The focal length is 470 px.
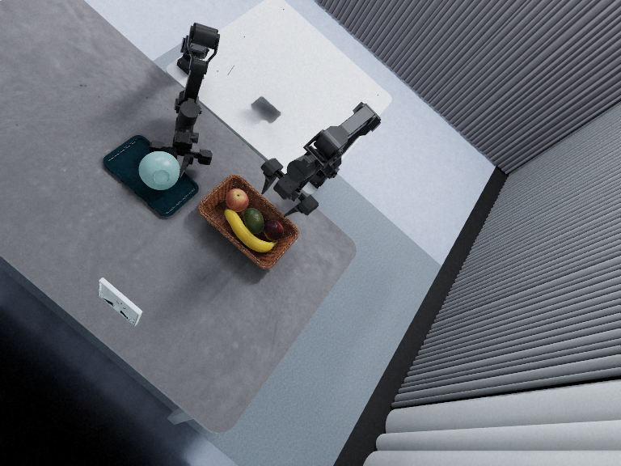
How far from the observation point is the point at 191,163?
4.923ft

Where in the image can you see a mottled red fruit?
[238, 201]

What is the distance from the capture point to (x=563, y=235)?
7.015ft

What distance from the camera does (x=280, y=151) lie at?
5.667ft

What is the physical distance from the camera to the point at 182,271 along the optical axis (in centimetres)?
140.9

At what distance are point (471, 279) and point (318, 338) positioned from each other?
3.071 feet

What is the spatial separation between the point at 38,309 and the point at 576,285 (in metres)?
2.102

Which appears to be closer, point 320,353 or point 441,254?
point 320,353

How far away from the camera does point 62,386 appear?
5.991ft

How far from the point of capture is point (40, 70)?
147.5cm

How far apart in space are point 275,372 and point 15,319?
108.8 centimetres

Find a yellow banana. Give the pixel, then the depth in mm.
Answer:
[247, 239], 1482 mm

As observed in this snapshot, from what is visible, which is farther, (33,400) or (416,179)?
(416,179)

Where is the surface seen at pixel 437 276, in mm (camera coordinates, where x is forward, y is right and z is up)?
(2797, 753, -256)

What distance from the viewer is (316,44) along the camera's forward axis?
6.648 feet

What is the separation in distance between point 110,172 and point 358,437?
5.303 feet

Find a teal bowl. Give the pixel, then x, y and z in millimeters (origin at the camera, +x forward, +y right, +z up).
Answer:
[164, 173], at (1391, -429, 175)

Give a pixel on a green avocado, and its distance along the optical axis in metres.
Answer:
(252,216), 1.495 metres

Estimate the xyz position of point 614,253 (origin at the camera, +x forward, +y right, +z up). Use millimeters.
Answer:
(1740, 1118, -76)

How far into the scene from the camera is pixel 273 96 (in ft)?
5.958

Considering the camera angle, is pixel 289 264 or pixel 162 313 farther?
pixel 289 264
